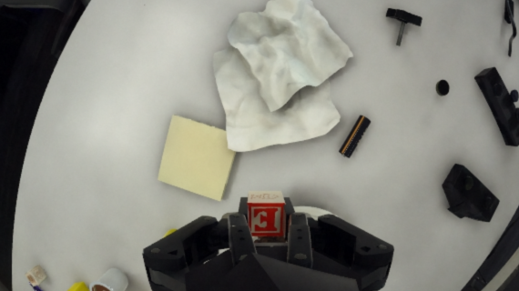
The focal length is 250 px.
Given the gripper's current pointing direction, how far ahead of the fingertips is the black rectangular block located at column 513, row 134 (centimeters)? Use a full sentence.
Looking down the gripper's axis, the fingertips are behind the black rectangular block located at column 513, row 134 by 3.8 centimeters.
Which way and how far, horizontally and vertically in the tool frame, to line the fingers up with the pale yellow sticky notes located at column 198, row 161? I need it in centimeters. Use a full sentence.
The in-plane displacement from the gripper axis to the pale yellow sticky notes located at column 198, row 161 amounts to 6.9 centimeters left and 2.8 centimeters up.
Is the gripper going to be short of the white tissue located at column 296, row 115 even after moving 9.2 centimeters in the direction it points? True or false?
false
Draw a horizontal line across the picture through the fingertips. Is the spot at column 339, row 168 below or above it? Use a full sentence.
The spot at column 339, row 168 appears above the fingertips in the picture.
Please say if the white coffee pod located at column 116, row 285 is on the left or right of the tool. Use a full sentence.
To bring the tool in line with the white coffee pod located at column 116, row 285, nudge it left.
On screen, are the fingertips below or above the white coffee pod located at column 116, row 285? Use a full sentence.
In the frame, the fingertips are above the white coffee pod located at column 116, row 285.
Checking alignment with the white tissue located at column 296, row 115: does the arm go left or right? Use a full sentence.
Relative to the gripper, the white tissue located at column 296, row 115 is on the right.
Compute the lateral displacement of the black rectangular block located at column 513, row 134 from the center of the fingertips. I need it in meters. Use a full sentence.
Lining my fingers up with the black rectangular block located at column 513, row 134 takes a sideways move of 0.370 meters right.
